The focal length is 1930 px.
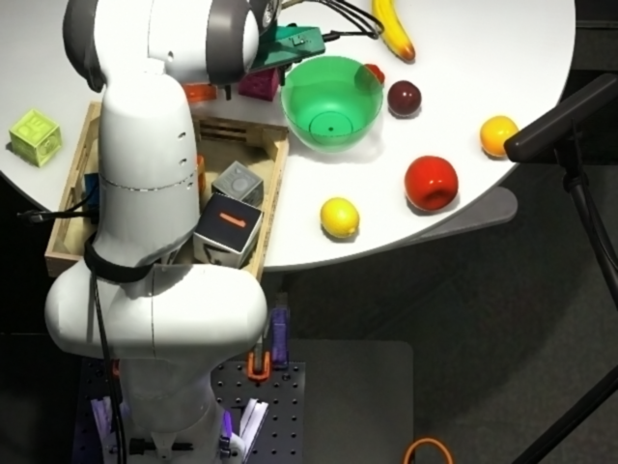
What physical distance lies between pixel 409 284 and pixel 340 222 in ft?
2.943

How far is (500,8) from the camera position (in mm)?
3047

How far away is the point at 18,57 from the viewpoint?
2.990 meters

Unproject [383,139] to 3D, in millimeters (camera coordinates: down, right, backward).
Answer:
(-139, 113, -2899)

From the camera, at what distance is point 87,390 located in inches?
102.55

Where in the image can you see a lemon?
[332,214]

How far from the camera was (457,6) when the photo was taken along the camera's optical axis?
304.9 cm

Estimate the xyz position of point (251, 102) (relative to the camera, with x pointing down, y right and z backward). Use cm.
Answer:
(-19.7, -8.8, -293.8)

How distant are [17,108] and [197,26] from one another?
89.8 centimetres

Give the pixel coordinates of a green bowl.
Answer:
(328, 98)

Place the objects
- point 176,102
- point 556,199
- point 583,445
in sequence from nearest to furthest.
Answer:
point 176,102
point 583,445
point 556,199

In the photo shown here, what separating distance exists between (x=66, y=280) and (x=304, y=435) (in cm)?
50.8

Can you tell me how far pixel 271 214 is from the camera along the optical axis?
2780mm

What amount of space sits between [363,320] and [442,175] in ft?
2.811

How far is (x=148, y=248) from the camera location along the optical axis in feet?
7.007

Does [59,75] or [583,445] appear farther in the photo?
[583,445]

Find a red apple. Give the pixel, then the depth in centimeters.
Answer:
(426, 173), 277.5 centimeters

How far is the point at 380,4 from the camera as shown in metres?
3.004

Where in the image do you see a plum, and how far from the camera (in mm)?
[406, 93], 2887 mm

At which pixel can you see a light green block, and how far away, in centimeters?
[34,126], 285.0 centimeters

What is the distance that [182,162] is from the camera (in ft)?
6.915

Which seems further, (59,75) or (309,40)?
(59,75)
